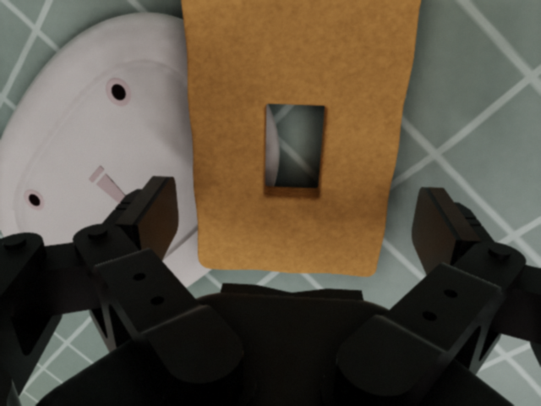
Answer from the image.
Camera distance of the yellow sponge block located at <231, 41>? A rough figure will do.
13 cm.
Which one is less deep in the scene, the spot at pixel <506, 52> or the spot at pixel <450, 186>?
The spot at pixel <506, 52>.
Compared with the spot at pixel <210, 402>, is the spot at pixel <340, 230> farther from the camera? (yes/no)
Yes.
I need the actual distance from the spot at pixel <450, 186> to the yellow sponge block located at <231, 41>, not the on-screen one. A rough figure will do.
10 cm.
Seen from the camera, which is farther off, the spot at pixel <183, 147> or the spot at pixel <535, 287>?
The spot at pixel <183, 147>.
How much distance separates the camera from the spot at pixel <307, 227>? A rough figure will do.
16 cm.
